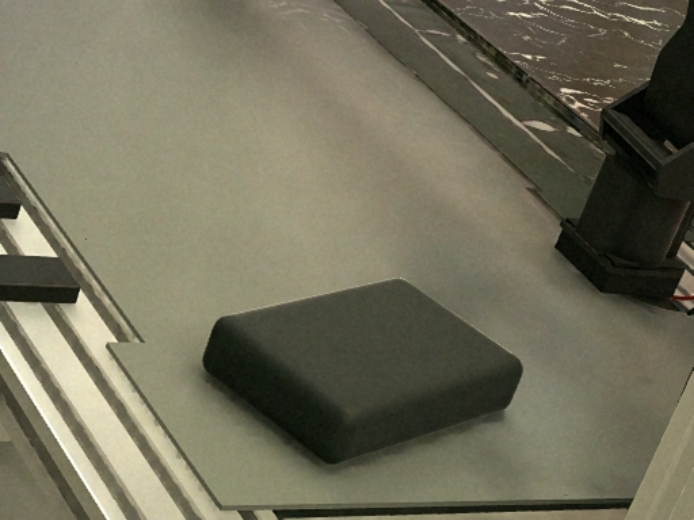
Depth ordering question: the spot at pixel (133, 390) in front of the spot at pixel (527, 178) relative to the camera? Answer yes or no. Yes
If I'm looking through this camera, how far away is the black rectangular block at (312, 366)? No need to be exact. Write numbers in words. Forty-one inches
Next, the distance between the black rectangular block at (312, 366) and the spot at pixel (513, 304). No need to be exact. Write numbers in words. Eleven inches
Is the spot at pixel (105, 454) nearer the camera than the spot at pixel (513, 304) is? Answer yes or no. Yes
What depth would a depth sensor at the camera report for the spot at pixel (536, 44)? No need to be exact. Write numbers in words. Seventy inches
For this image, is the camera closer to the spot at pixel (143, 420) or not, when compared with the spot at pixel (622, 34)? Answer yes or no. Yes
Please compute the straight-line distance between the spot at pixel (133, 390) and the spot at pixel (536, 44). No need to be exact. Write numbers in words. Thirty-two inches
